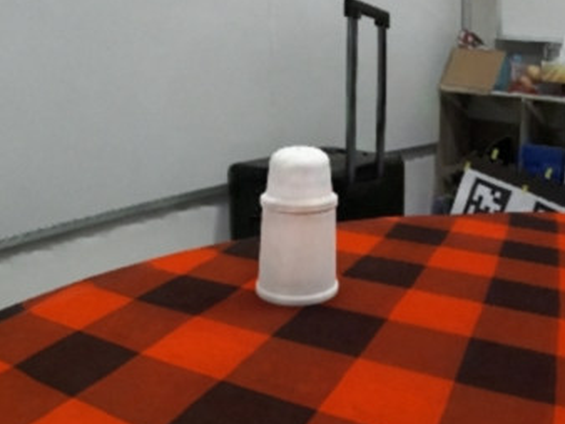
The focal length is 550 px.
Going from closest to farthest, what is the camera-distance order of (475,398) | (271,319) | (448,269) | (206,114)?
(475,398) → (271,319) → (448,269) → (206,114)

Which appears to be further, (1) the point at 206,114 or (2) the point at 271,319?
(1) the point at 206,114

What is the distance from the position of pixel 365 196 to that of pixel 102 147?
24.80 inches

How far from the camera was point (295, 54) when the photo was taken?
147.8 cm

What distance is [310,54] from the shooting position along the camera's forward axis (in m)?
1.52

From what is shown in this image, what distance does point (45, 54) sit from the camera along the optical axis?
95.2 cm

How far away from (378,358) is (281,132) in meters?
1.30

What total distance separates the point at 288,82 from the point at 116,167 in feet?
1.88

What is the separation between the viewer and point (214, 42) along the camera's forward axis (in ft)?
4.14

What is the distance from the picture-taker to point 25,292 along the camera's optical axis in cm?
100.9

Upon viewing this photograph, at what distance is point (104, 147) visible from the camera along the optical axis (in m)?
1.09

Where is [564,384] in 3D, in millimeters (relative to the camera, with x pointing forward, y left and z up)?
(189, -111, -64)

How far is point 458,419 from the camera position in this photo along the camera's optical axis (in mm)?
171

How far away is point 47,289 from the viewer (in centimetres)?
104.6

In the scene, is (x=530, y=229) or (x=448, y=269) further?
(x=530, y=229)

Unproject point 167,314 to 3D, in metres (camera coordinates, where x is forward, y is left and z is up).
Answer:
(0.253, 0.054, -0.048)

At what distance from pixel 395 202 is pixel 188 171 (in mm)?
560
